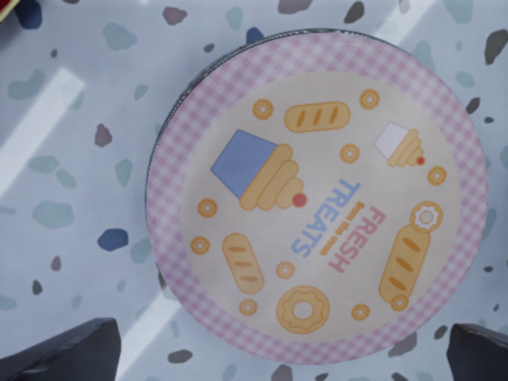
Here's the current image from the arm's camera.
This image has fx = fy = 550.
L/R offset from the jaws to the round tin lid seen at column 317, row 244 (centimetres; use signs: + is right) = 1.8
sensor-to-round tin lid seen at column 317, row 244 distance (centimetres) = 21.1
fingers to the spot at column 444, row 8 forward along the tool axis (centimetres) = 18.1
the spot at column 444, row 8 offset left or right of the fingertips (centimetres; count right as positive) = 8.8
Euclidean distance to the spot at column 286, row 179 from fingertips (centimetres) = 7.6
forward reach from the gripper tips to the spot at column 402, row 305 (centimetres) = 5.6
